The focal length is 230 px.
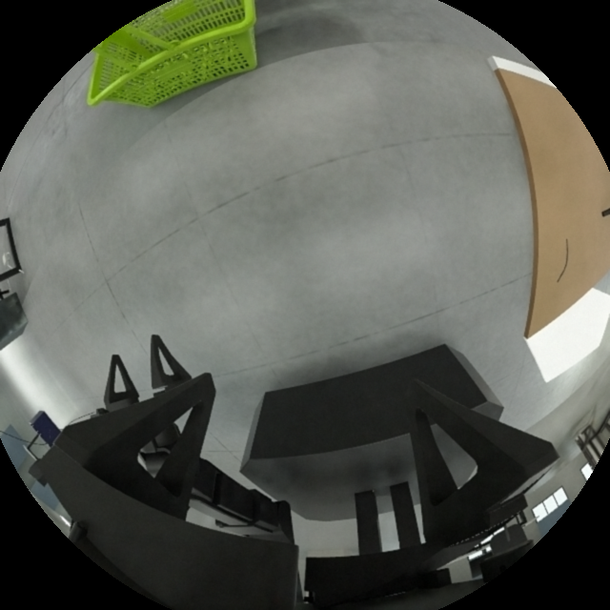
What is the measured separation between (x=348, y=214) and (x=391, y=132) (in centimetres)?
20.6

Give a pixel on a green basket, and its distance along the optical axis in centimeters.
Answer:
[247, 52], 22.3 centimeters

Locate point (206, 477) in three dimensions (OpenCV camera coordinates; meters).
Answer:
(-0.145, 0.253, 0.249)

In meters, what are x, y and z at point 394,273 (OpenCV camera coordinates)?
(0.194, -0.070, 0.471)

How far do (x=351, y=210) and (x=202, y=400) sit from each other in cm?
42.8

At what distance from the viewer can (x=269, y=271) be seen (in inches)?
18.96

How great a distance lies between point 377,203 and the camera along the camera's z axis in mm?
414

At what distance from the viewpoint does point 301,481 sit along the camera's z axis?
1.378 feet

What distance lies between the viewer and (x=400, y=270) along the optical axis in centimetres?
46.7

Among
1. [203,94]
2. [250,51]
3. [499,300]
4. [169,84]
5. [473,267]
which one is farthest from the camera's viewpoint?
[499,300]

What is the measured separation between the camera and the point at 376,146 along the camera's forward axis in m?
0.365

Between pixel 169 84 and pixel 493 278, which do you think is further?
pixel 493 278

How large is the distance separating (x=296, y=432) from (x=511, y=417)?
3.689 feet

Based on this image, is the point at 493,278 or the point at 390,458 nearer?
the point at 390,458

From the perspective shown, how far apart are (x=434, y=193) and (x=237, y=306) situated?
0.509m

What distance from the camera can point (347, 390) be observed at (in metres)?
0.490

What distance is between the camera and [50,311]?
1.881ft

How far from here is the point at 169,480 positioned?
0.066 meters
